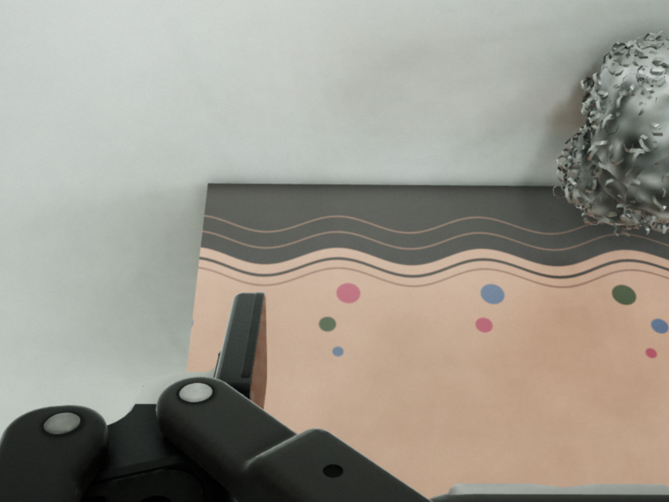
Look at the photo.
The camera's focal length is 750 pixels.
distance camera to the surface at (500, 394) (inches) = 9
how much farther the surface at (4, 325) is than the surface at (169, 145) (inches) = 4
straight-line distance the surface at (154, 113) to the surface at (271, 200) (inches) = 2
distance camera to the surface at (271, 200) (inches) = 11
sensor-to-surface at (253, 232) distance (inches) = 11
